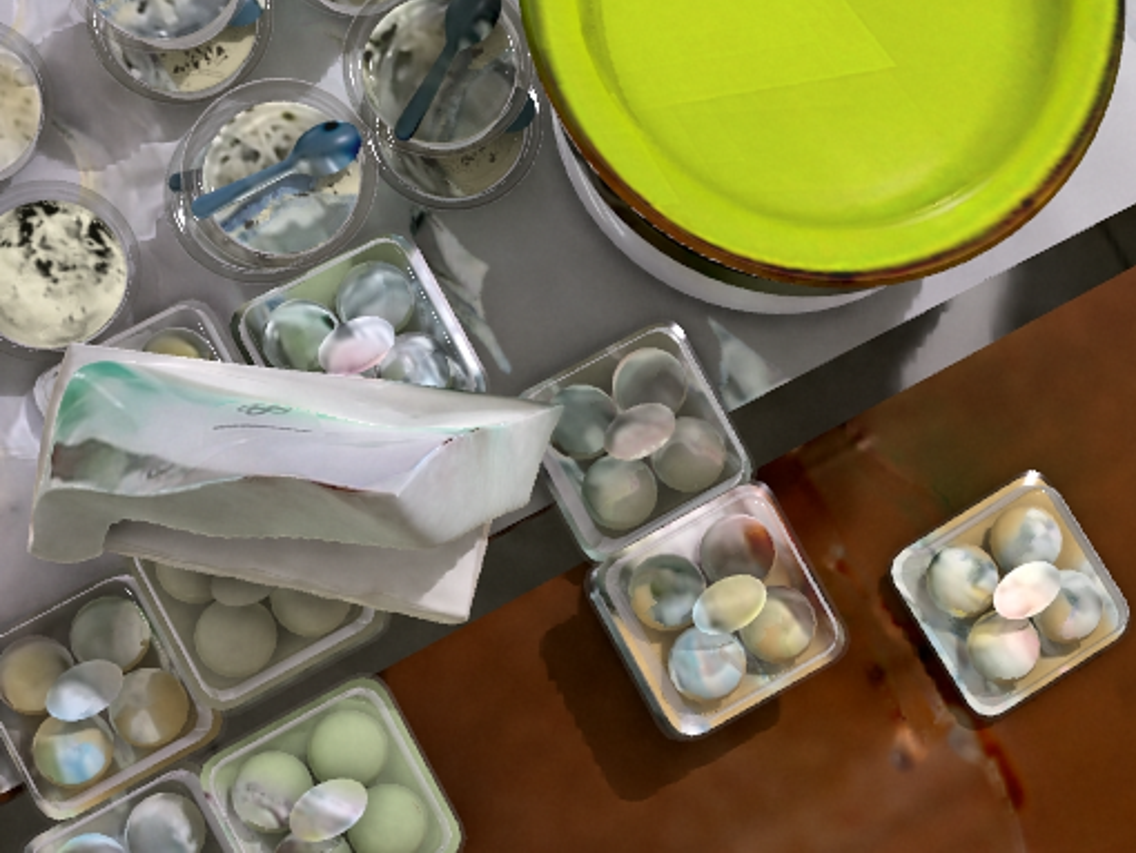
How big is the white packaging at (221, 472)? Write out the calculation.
True span ≈ 17.9 cm
Edge pixels: (40, 447), (505, 513)
Span in the image = √((505 - 40)² + (513 - 447)²) = 470 px
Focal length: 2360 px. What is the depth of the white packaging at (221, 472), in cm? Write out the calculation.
Distance from the camera = focal length · true span / span in the image = 2360 · 17.9 / 470 = 89.9 cm
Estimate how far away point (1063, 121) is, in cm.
93.5
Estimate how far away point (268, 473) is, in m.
0.86
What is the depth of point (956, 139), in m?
0.93
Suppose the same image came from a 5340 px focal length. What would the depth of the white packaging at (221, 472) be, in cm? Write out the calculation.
Distance from the camera = focal length · true span / span in the image = 5340 · 17.9 / 470 = 203.4 cm
